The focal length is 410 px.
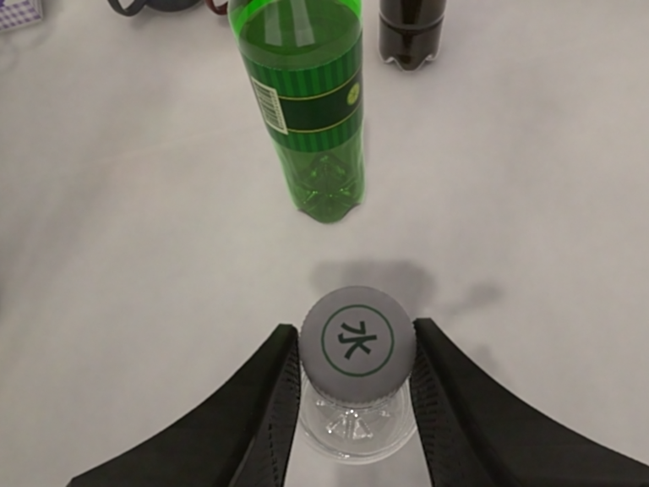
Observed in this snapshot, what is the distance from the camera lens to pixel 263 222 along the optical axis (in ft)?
1.088

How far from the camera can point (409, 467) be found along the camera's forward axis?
24.6 centimetres

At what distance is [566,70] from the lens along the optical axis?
1.212ft

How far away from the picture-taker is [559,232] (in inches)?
11.84

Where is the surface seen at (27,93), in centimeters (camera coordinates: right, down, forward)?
(-29.4, -14.9, 42.4)

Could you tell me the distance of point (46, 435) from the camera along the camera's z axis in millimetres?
279

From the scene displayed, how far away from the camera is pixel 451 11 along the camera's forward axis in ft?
1.376

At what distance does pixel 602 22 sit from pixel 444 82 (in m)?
0.180

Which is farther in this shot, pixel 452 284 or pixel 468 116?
pixel 468 116

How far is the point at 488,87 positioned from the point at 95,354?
39.2 centimetres

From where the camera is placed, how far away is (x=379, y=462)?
0.817 feet

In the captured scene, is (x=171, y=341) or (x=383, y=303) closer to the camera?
(x=383, y=303)

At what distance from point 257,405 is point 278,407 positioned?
0.63 inches

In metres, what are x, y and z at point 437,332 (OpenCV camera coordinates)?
(0.029, 0.023, 0.103)

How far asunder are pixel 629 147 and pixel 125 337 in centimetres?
42.6

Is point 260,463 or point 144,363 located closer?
point 260,463

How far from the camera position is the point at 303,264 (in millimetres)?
312

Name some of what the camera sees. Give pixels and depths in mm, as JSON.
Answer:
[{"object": "green soda bottle", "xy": [299, 49], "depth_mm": 173}, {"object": "clear water bottle", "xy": [363, 354], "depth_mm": 103}]
